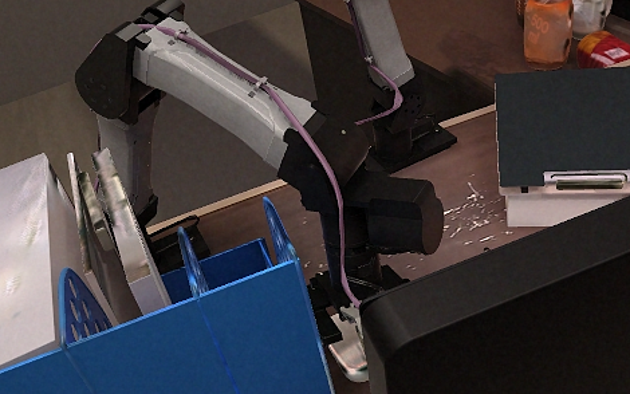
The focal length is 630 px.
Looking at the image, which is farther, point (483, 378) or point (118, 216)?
point (118, 216)

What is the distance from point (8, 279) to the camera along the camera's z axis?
52.5 centimetres

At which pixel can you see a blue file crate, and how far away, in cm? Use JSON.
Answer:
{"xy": [172, 375], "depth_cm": 51.7}

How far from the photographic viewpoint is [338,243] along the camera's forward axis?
2.153ft

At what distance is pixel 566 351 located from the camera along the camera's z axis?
31.6cm

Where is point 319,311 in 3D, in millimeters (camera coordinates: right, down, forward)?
(5, 127, 700)

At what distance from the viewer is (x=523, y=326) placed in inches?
11.15

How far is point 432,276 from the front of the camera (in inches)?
11.03

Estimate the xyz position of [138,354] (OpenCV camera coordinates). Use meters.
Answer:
(-0.137, 0.123, 0.492)

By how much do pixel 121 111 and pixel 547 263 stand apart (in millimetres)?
516

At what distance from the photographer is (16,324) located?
486 mm

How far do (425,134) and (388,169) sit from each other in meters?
0.098

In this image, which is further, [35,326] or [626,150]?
[626,150]

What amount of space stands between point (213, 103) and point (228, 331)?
232mm

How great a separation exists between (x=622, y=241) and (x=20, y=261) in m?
0.467

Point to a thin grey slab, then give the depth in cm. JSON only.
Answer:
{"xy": [138, 288], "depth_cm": 48.8}

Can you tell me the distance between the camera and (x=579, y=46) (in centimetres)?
143.0

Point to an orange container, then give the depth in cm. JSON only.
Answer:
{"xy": [554, 32], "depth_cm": 141.1}

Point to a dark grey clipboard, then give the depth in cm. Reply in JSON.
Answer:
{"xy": [587, 129], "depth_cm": 93.8}

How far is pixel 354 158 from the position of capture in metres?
0.617

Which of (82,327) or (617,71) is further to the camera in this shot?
(617,71)
